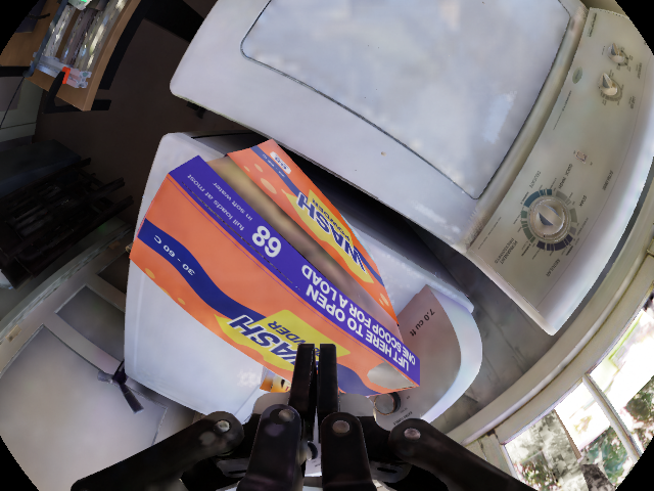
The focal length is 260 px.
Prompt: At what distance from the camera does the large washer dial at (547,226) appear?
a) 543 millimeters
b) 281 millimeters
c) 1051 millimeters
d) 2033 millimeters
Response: b) 281 millimeters

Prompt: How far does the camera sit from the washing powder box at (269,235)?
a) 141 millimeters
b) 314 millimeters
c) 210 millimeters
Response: a) 141 millimeters

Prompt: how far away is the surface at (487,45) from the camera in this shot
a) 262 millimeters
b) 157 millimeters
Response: a) 262 millimeters

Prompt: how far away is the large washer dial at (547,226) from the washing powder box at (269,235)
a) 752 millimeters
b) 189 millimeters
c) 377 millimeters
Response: c) 377 millimeters

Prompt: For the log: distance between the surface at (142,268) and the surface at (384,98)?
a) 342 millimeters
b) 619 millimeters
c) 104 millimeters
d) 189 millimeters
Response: a) 342 millimeters

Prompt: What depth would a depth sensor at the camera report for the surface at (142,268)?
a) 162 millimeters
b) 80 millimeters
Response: a) 162 millimeters

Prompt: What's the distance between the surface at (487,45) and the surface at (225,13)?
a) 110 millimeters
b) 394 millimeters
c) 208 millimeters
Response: b) 394 millimeters

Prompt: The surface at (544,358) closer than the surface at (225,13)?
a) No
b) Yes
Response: a) No

